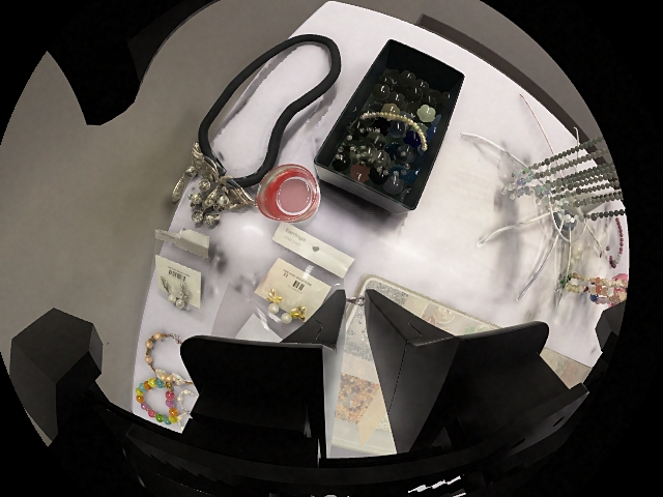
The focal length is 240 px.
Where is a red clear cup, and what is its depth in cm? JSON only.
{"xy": [297, 200], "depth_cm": 17.9}
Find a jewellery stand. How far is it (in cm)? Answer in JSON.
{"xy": [579, 204], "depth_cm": 9.5}
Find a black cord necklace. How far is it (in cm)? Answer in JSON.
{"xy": [235, 195], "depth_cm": 17.2}
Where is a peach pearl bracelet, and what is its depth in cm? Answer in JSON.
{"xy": [177, 383], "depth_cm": 17.7}
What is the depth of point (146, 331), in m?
0.183
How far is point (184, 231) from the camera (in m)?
0.164
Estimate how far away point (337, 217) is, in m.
0.181
